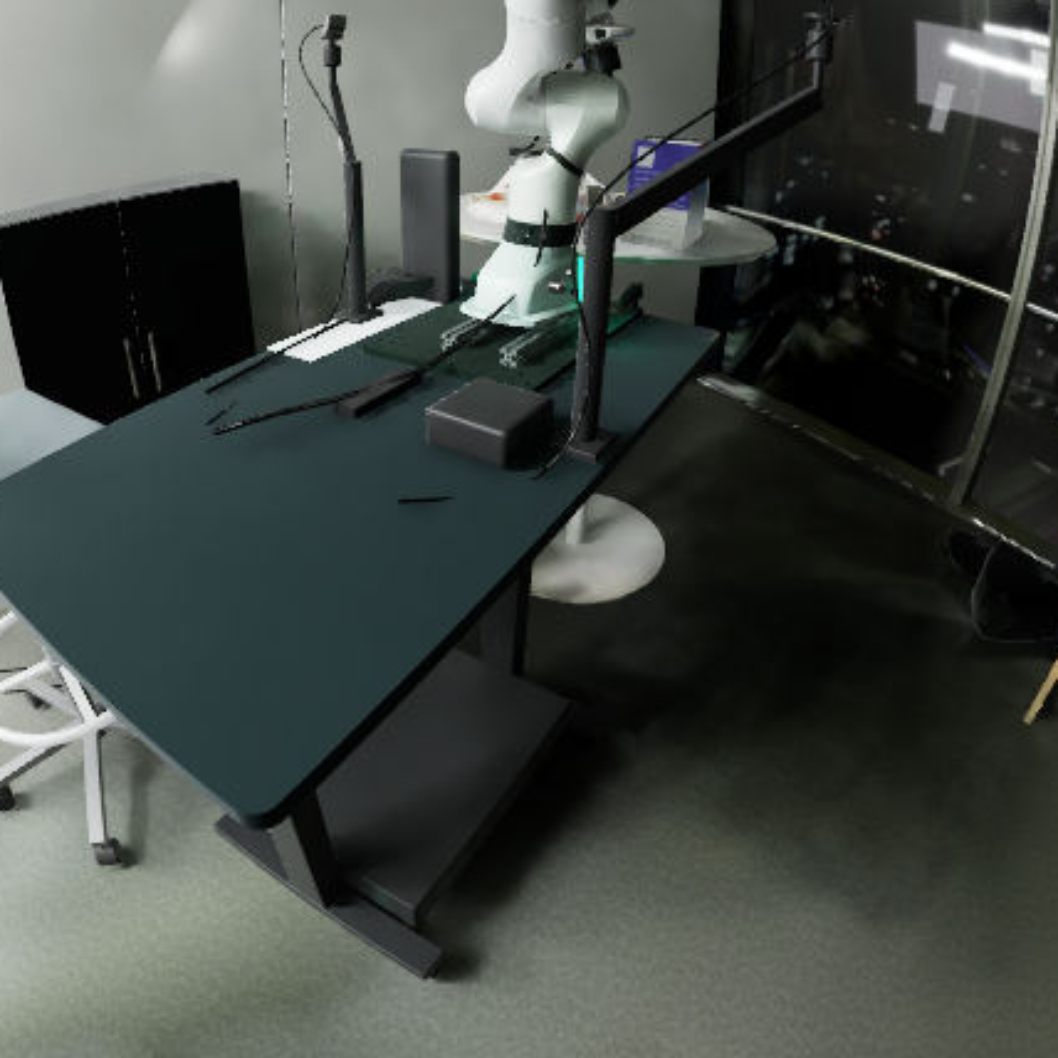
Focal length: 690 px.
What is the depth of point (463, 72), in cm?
201.4
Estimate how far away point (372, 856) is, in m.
1.116
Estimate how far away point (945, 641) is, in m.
1.762
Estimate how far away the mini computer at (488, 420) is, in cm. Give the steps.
True size: about 13.1 cm
Edges: (436, 403), (543, 438)
Apparent size = sqrt((543 - 436)^2 + (438 - 403)^2) = 113 px
Depth = focal length * true size / apparent size = 690 * 13.1 / 113 = 80.0 cm
